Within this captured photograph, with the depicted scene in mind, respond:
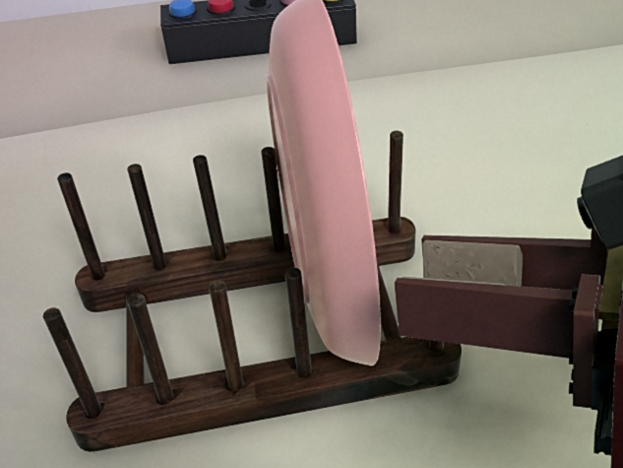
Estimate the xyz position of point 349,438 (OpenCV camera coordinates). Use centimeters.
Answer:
(2.1, 11.1, 43.1)

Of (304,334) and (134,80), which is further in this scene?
(134,80)

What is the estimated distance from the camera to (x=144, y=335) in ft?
1.288

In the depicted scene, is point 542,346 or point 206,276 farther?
point 206,276

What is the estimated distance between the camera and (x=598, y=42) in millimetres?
715

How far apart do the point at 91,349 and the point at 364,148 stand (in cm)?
25.5

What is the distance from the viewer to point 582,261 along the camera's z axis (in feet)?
0.978

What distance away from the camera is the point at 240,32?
0.709 m

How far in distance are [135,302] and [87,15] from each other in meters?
0.501

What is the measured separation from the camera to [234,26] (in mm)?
704

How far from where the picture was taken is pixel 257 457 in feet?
1.399

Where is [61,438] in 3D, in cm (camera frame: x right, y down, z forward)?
(-13.6, 11.2, 44.4)

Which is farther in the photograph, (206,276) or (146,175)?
(146,175)

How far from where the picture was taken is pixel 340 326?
360mm

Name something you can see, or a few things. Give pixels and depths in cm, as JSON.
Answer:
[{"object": "pink plate", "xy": [315, 230], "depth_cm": 33.9}, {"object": "wooden dish rack", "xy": [130, 425], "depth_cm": 42.5}]

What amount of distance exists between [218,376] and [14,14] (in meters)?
0.523

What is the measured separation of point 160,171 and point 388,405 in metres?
0.268

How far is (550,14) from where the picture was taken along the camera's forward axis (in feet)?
2.481
